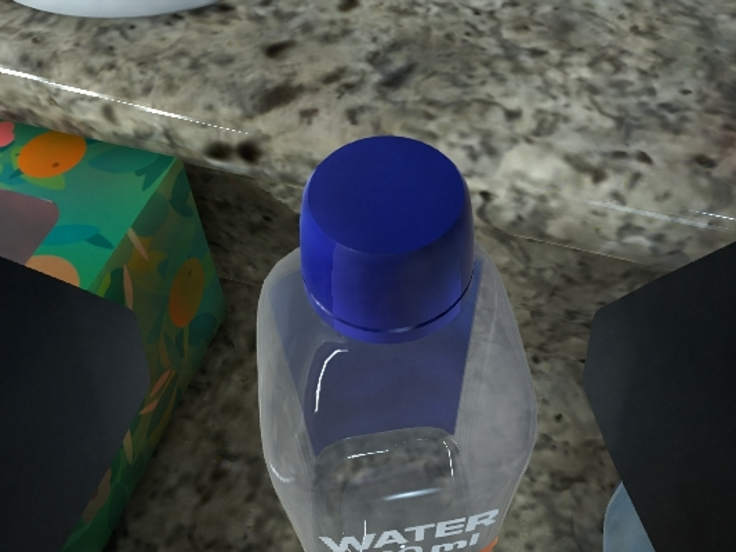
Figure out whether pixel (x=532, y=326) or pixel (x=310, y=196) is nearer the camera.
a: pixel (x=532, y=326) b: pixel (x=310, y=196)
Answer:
b
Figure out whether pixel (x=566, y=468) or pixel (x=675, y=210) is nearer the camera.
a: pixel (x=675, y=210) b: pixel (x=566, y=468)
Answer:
a
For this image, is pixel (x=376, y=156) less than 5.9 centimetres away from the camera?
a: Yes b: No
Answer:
b
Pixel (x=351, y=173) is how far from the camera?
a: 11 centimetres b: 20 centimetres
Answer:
a
